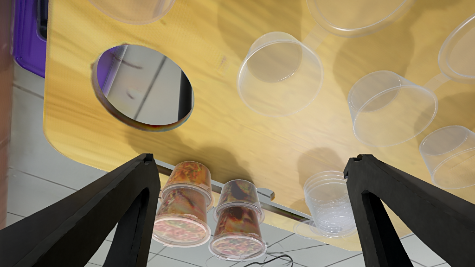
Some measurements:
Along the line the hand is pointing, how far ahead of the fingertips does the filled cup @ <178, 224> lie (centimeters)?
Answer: The remaining forward travel before the fingers are even with the filled cup @ <178, 224> is 5.0 cm.
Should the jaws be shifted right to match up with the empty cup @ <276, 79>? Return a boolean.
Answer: true
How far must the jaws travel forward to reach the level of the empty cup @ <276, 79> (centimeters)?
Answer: Only counting the approach direction, the empty cup @ <276, 79> is forward of the fingertip plane by 10.2 cm.
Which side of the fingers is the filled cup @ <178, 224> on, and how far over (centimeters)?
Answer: To line the gripper up with the filled cup @ <178, 224>, it needs to move 5.5 cm to the left.
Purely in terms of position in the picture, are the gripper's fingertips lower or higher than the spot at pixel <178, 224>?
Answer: The gripper's fingertips are higher in the picture.
